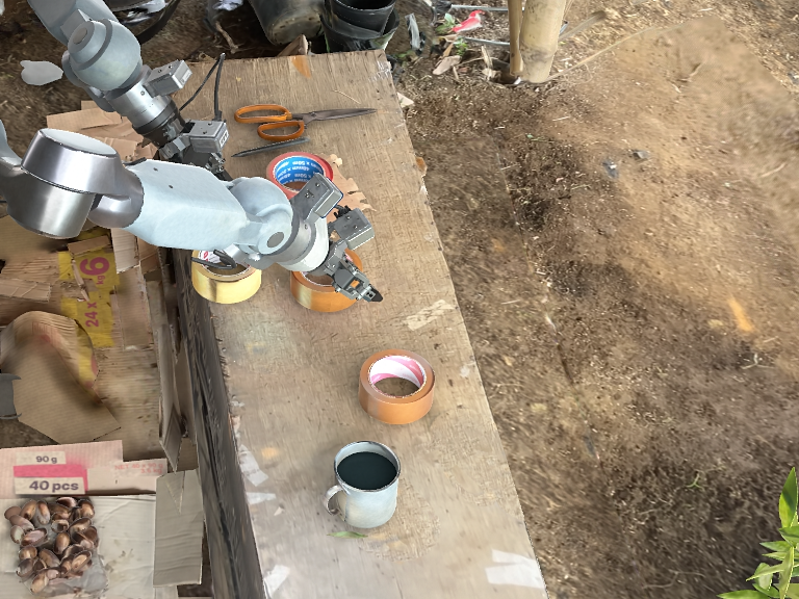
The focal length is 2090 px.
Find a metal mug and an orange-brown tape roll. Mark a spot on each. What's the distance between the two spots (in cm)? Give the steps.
Metal mug: at (378, 479), depth ~ 272.4 cm
Orange-brown tape roll: at (370, 397), depth ~ 285.9 cm
Difference in the image plane ~ 10.1 cm
Depth difference = 285.9 - 272.4 = 13.5 cm
Distance = sqrt(difference in the image plane**2 + depth difference**2) = sqrt(10.1**2 + 13.5**2) = 16.9 cm
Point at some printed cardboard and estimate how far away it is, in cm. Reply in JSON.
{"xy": [55, 473], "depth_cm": 311.1}
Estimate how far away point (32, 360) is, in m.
3.256
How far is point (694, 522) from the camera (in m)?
3.135
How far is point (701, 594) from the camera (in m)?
3.047
